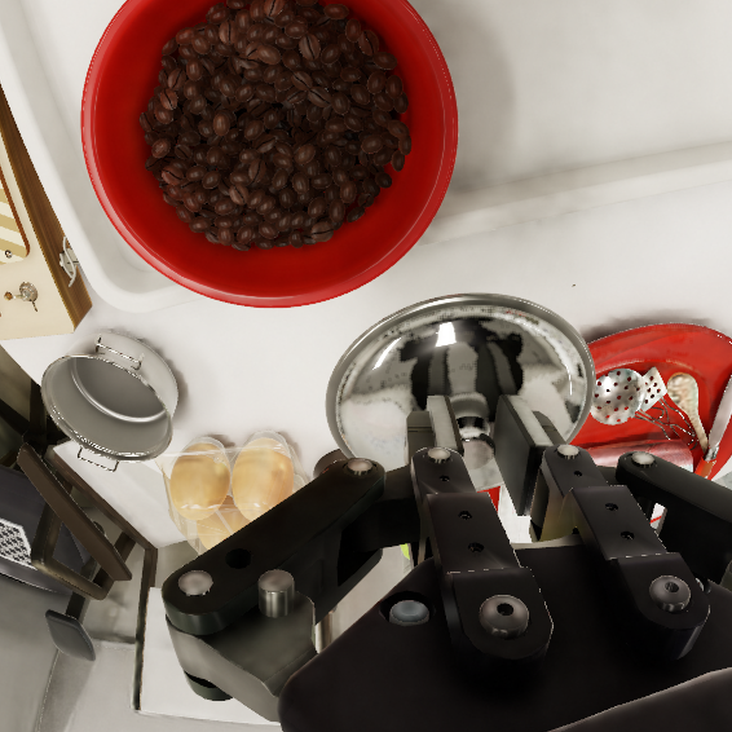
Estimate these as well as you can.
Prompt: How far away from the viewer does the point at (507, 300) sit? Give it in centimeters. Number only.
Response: 15.0

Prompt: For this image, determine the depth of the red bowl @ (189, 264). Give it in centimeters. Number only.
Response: 23.7

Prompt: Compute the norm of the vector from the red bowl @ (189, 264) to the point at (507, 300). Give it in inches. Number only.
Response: 6.1

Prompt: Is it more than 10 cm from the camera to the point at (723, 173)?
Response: yep

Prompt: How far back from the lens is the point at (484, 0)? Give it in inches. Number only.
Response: 7.9

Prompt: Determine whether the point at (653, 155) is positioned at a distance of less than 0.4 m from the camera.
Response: yep

